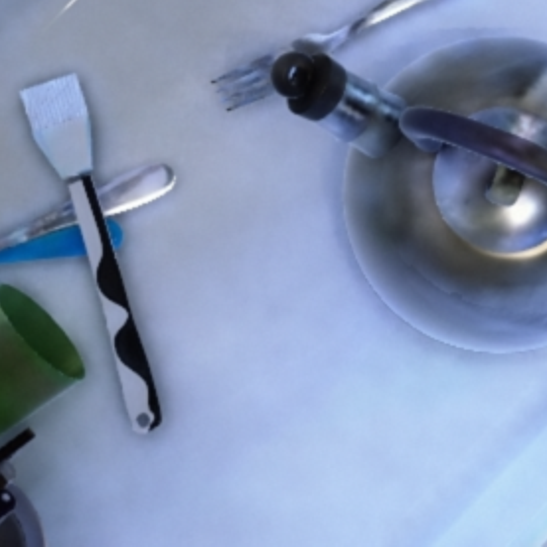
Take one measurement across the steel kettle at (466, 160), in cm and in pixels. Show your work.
Physical span ≈ 18.2 cm
Edge pixels: (457, 41), (482, 353)
Span in the image = √((482 - 457)² + (353 - 41)²) = 313 px
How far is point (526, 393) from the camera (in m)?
1.126
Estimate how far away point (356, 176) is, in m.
1.045
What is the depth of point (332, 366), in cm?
112.8
